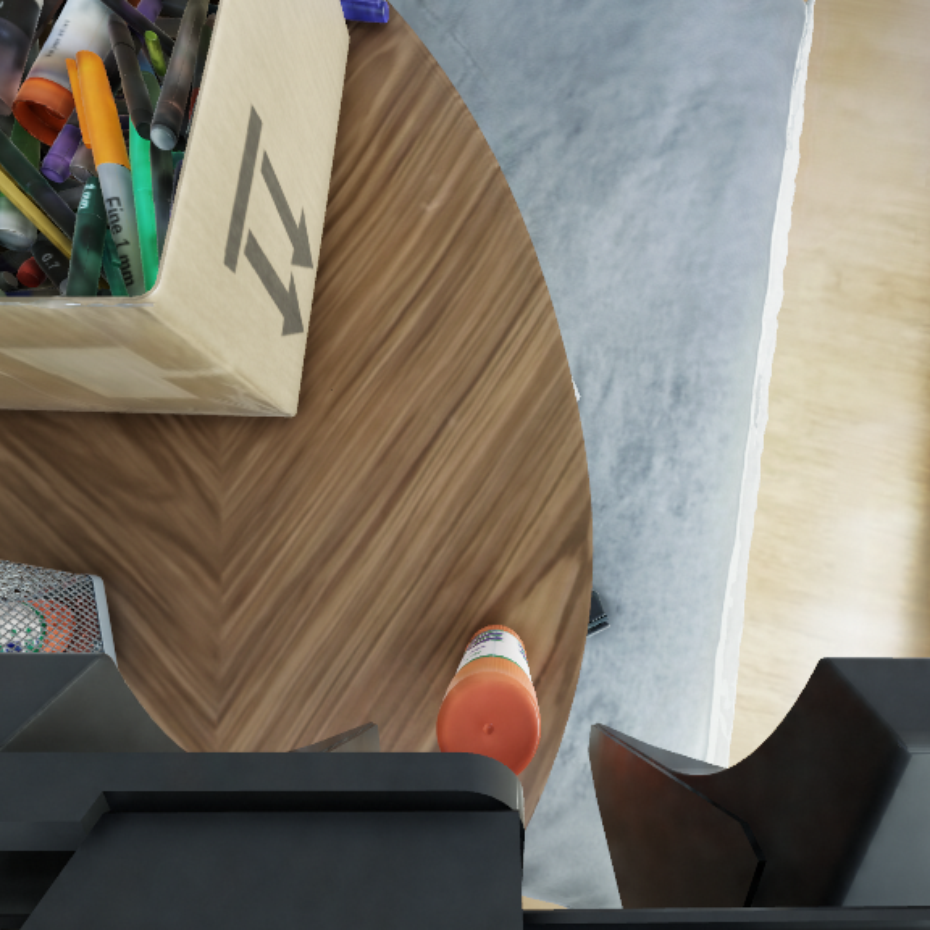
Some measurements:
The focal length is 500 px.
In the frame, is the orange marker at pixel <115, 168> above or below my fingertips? above
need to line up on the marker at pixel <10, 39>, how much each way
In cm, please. 20.8 cm left, 21.8 cm up
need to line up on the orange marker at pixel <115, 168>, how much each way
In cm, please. 15.8 cm left, 16.5 cm up
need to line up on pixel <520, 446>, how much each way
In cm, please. 1.5 cm right, 4.4 cm up
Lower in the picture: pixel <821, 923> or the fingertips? pixel <821, 923>
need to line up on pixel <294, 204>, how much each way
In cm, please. 8.8 cm left, 15.3 cm up
